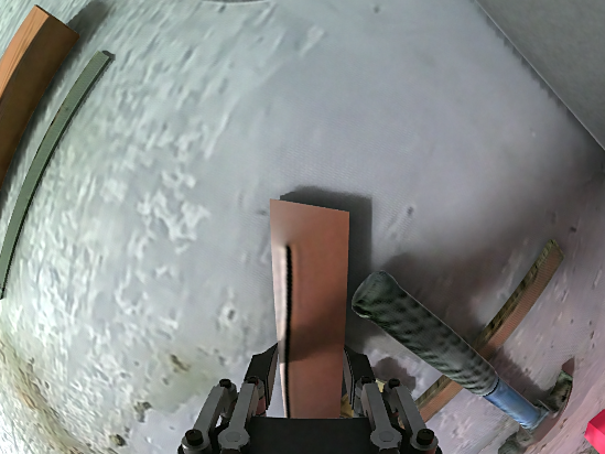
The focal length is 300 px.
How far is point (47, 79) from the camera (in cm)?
17.6
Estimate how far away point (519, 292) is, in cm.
18.9
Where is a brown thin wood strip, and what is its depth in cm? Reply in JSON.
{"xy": [498, 337], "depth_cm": 19.1}
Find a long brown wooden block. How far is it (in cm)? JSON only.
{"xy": [44, 33], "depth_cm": 14.0}
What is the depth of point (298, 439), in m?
0.089
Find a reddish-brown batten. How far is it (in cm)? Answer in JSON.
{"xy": [314, 279], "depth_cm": 17.3}
